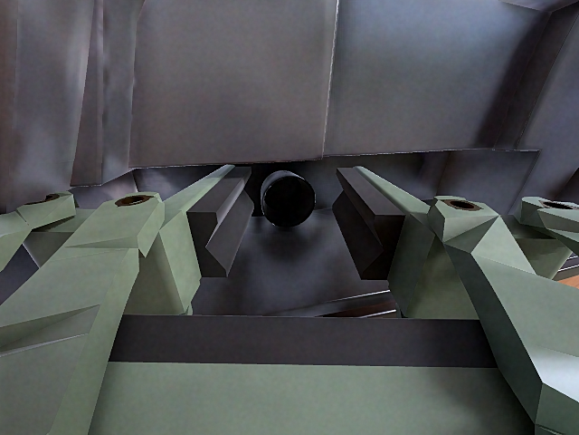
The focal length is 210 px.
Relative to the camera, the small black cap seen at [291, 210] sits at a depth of 5 inches.
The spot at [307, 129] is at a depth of 3 inches.
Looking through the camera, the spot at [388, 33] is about 3 inches away.
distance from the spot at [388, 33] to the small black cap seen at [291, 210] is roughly 3 inches
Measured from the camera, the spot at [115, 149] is 2 inches away.
